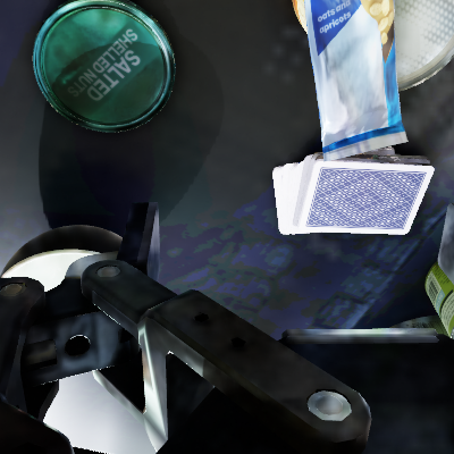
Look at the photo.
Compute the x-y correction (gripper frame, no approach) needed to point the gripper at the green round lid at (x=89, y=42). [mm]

left by 96 mm; up by 30 mm

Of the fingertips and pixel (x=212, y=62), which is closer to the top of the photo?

pixel (x=212, y=62)

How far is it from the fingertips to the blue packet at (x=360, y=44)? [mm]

approximately 135 mm

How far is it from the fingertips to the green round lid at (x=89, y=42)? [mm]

approximately 212 mm

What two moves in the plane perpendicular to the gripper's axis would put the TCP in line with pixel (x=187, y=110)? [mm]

left by 39 mm; down by 17 mm

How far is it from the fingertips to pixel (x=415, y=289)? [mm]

approximately 365 mm

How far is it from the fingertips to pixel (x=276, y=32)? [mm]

approximately 201 mm

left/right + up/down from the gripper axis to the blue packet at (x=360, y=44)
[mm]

right by 49 mm; up by 37 mm

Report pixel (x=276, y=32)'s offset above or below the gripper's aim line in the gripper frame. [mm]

up by 34 mm

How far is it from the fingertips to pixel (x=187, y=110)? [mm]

approximately 211 mm

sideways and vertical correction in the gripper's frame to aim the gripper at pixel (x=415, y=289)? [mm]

right by 164 mm; down by 196 mm

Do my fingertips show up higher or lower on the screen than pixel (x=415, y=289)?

higher

